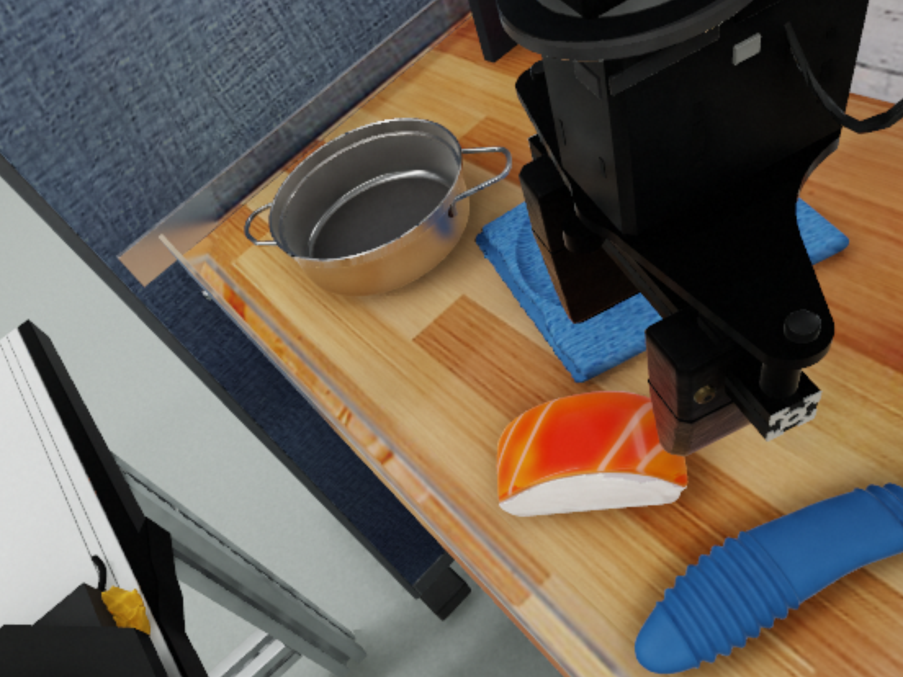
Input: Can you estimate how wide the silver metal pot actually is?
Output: ~10.0 cm
